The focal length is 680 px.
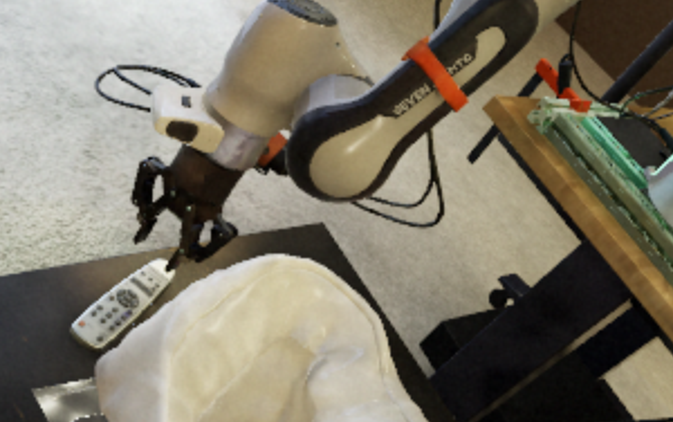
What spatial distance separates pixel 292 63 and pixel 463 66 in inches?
6.44

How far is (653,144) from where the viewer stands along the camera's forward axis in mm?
1137

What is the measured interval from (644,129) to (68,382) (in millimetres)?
979

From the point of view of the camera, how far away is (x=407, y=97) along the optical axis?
60.2 centimetres

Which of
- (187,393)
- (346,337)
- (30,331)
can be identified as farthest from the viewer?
(30,331)

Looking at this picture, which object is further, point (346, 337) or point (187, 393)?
point (346, 337)

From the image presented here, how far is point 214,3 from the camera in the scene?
228.9cm

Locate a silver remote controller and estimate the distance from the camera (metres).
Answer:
(135, 295), 0.830 metres

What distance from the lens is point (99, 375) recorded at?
525 millimetres

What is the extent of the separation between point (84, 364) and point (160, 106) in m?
0.313

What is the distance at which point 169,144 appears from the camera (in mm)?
1701

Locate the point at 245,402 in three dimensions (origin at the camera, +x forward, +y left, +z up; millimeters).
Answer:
(574, 79, -166)

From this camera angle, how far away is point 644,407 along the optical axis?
1970mm

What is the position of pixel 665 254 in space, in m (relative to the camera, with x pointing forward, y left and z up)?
(0.926, -0.440, -0.060)

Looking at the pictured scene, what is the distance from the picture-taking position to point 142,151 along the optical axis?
64.41 inches

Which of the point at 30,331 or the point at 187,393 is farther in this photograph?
the point at 30,331

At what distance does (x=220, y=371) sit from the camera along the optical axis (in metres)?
0.488

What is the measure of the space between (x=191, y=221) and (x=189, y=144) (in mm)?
110
